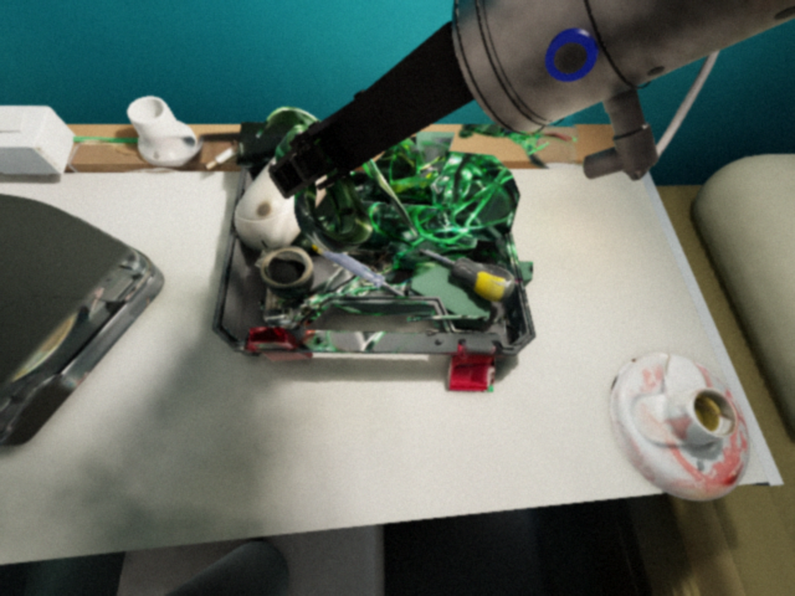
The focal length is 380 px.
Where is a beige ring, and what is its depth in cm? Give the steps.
Position in the image: (306, 278)
Endpoints: (264, 283), (311, 259)
Apparent size = √((311 − 264)² + (283 − 259)²) = 53 px
True size ≈ 5.0 cm
Distance = focal length × true size / apparent size = 380 × 5.0 / 53 = 35.8 cm
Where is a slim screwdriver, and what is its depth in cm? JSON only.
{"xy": [362, 273], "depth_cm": 39.0}
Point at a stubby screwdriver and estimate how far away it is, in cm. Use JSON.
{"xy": [495, 282], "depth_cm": 34.8}
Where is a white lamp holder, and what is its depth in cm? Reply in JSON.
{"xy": [651, 407], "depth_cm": 36.5}
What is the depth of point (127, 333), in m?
0.373
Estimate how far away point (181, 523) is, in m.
0.314
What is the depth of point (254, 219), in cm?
36.2
